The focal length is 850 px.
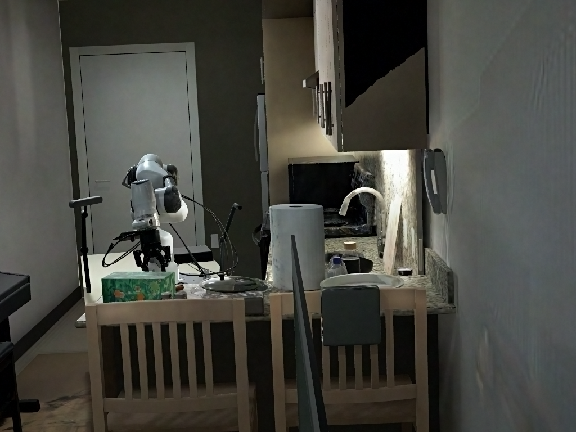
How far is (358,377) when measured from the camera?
2.547m

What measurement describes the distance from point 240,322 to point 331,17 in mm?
1206

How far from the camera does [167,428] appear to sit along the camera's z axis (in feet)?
8.556

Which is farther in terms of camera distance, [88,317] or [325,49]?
[325,49]

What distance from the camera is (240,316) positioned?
2518mm

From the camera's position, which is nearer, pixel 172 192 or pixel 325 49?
pixel 172 192

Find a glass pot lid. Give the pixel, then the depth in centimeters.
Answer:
[234, 284], 277.1 centimeters

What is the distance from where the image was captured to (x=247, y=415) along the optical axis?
2.561 m

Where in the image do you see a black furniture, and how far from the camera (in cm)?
(5, 347), 411.3 cm

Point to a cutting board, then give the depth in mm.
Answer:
(396, 212), 3650 mm

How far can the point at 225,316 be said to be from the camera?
8.262 ft

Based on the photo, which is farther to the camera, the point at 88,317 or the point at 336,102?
the point at 336,102

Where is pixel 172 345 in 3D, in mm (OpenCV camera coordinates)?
(-339, 382, 2514)

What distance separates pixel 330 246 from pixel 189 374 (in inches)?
79.41

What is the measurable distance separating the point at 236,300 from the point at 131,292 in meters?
0.496

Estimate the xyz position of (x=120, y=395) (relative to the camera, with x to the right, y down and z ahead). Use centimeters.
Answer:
(-57.3, 61.1, 291.5)

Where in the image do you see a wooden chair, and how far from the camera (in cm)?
(405, 408), 268.6 cm

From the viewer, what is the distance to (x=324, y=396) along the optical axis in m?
2.555

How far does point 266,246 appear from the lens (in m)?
4.754

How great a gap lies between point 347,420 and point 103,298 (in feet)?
2.984

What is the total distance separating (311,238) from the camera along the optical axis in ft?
9.648
